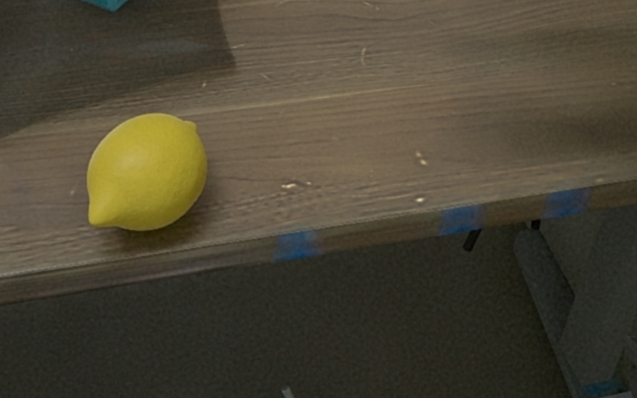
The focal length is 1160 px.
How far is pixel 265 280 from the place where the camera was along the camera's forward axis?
5.842 ft

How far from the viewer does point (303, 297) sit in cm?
176.1

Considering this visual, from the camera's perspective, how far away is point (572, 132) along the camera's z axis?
734 mm

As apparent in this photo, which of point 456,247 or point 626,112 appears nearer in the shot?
point 626,112

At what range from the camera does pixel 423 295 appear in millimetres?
1780

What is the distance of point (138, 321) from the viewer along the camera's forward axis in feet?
5.603

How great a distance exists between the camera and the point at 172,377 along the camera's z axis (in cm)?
164.0

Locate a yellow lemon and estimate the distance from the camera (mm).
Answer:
[152,170], 609 mm

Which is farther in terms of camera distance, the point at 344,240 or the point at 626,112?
the point at 626,112

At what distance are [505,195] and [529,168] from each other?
30 millimetres

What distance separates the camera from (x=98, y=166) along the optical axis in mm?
615

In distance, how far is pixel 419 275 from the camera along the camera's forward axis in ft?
5.934

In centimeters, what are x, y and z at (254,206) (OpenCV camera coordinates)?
(-3.7, 0.4, 66.8)

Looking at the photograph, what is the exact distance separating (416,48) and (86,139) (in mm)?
234

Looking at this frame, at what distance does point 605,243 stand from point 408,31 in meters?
0.782

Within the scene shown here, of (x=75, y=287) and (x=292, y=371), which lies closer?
(x=75, y=287)

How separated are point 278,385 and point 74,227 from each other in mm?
1029

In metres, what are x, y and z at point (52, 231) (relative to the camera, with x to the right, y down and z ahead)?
(-0.148, 0.018, 0.644)
